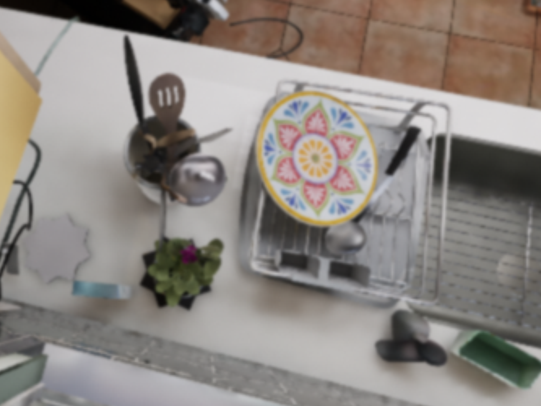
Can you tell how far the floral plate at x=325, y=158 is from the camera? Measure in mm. 910mm
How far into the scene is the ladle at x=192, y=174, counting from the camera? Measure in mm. 645mm
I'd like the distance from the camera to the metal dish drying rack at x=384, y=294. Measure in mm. 828mm
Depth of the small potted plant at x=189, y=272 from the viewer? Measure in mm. 777mm
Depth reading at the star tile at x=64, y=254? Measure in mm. 871mm
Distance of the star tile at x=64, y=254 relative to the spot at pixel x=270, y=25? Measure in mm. 1607mm
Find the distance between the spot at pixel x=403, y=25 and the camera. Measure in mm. 2197mm
